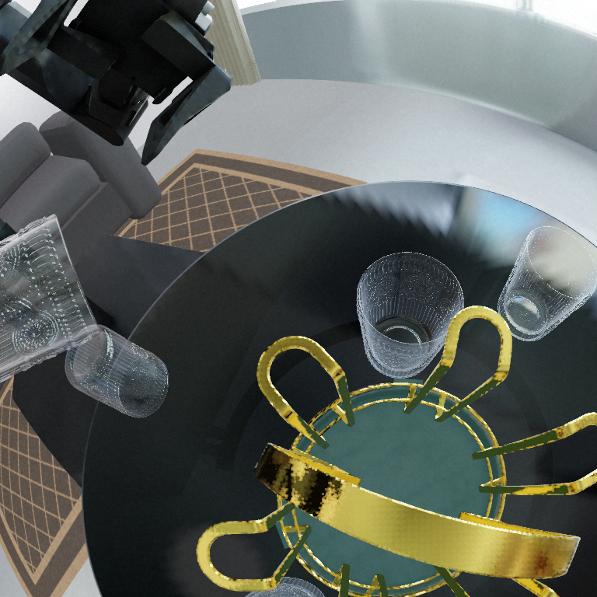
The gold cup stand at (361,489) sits 5.2 centimeters from the camera.
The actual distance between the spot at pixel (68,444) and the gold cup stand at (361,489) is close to 74.0 centimeters.
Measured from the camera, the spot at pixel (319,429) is 25.6 centimeters away.
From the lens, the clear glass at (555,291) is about 17.9 centimeters away.
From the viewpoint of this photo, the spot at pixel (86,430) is 50.4 centimeters away.
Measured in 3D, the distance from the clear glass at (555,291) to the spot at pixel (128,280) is 82.1 centimeters.
